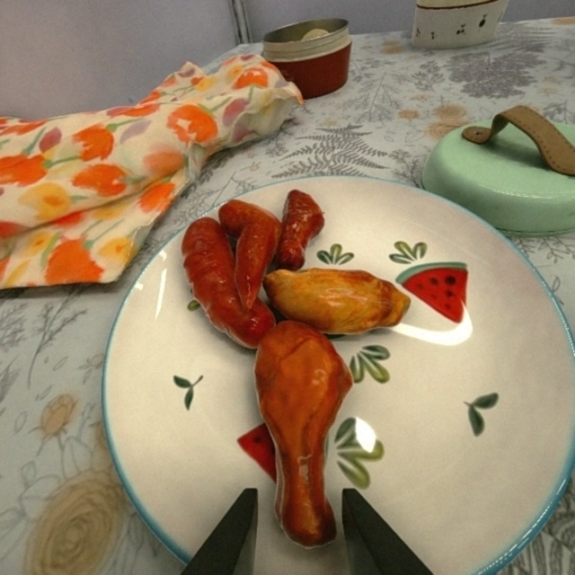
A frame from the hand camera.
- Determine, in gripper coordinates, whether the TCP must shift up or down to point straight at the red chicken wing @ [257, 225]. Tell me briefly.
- It's up.
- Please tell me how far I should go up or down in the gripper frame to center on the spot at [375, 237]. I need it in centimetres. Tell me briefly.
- Shift 9.7 centimetres up.
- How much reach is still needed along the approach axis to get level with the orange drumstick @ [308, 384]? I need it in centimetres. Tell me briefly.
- 1.1 centimetres ahead.
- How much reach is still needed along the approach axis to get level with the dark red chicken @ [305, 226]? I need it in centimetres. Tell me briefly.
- 7.6 centimetres ahead.
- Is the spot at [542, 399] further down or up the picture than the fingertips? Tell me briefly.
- In the picture, the spot at [542, 399] appears further up.
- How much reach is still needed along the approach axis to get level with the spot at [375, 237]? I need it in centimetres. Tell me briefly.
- 8.6 centimetres ahead.
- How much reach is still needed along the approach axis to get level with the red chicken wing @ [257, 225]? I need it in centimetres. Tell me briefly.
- 6.6 centimetres ahead.
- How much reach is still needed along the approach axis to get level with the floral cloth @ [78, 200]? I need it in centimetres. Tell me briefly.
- 13.5 centimetres ahead.
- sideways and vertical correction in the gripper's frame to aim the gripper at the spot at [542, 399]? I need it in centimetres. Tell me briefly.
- Shift 8.7 centimetres to the right and 2.7 centimetres up.
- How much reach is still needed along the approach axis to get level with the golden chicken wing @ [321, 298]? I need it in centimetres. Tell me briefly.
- 3.6 centimetres ahead.
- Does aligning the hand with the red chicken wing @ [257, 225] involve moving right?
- No.
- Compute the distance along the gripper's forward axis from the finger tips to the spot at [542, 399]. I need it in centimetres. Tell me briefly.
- 1.3 centimetres more.
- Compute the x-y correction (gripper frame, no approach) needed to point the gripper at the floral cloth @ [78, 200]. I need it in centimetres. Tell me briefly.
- It's 17.5 centimetres to the left and 13.6 centimetres up.
